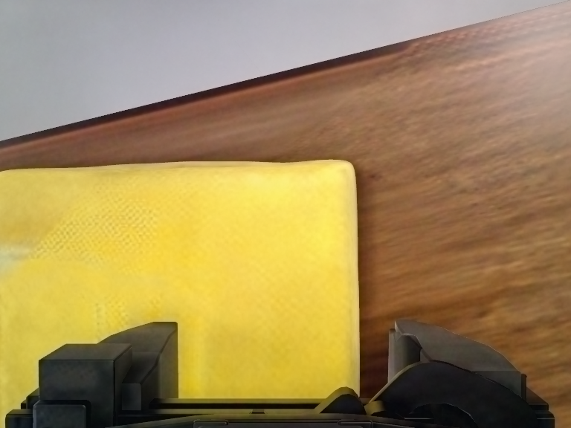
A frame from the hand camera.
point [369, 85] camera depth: 0.174 metres
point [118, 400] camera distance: 0.117 metres
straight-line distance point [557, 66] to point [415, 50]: 0.036 metres
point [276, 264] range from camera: 0.172 metres
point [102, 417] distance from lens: 0.114 metres
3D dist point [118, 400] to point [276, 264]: 0.064 metres
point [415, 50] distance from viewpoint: 0.173 metres
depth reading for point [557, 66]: 0.169 metres
